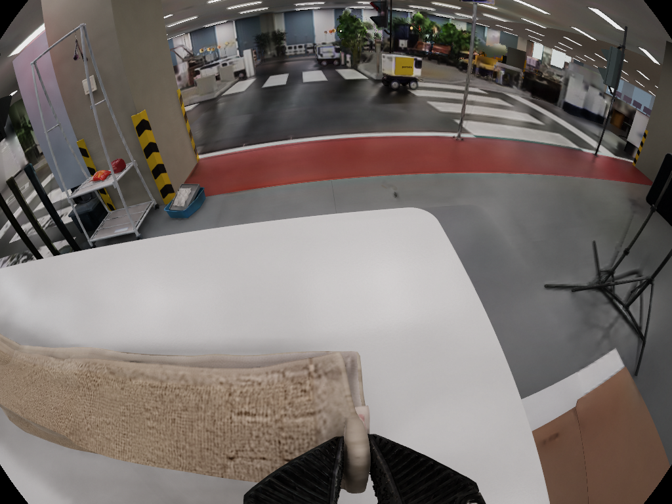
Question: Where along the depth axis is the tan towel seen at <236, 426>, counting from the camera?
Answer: 4.7in.

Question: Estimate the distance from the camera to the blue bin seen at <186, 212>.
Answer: 68.4in.

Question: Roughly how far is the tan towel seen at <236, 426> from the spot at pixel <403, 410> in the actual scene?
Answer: 6.1in.

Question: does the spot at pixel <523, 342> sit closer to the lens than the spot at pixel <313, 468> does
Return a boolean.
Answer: False

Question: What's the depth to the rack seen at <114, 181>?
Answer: 52.6in.

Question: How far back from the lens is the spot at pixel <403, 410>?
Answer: 8.4in.

